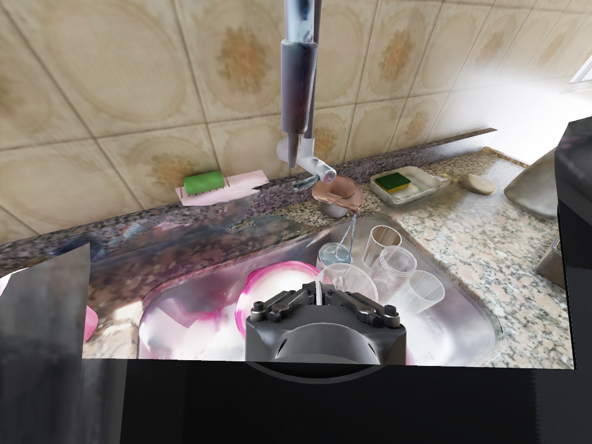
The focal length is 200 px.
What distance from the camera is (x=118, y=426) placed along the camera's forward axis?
0.015 meters

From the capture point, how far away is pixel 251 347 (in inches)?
4.40

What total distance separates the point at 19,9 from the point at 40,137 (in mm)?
130

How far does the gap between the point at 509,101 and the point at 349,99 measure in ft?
2.175

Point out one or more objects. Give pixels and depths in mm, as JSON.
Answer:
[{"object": "sponge tray", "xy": [421, 181], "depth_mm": 581}, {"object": "clear jar", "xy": [394, 273], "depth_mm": 373}, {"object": "beige oval block", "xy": [481, 185], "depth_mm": 556}]

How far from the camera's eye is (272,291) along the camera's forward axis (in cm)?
42.2

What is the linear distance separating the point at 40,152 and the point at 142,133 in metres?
0.122

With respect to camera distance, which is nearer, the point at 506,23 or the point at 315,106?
the point at 315,106

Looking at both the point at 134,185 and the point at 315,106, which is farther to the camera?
the point at 315,106

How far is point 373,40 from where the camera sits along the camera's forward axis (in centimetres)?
35.4

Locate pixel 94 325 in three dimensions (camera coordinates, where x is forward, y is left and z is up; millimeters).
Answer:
(292, 294, -151)

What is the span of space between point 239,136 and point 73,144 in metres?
0.228

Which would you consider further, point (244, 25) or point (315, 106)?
point (315, 106)

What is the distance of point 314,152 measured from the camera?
0.458 m

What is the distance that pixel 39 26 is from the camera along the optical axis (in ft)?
0.675

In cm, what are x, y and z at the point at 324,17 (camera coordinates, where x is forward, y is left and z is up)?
(30.3, -4.3, 30.9)

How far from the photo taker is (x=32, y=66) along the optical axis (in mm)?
220

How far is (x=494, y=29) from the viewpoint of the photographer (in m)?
0.449
